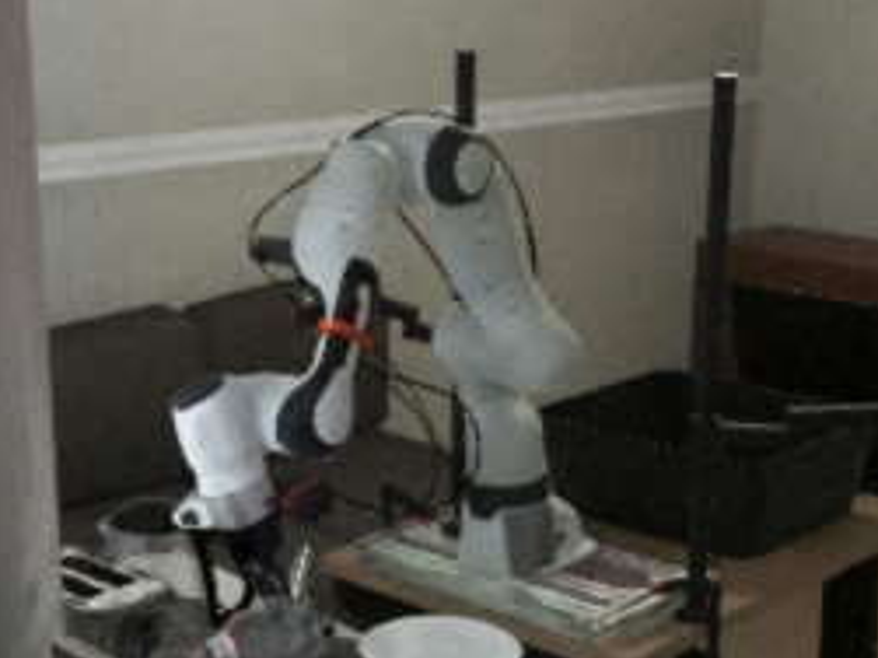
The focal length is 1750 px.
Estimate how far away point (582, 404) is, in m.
3.004
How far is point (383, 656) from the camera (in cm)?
184.8
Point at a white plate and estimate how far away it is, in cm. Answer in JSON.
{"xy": [442, 652], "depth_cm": 186.4}
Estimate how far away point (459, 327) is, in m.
2.502
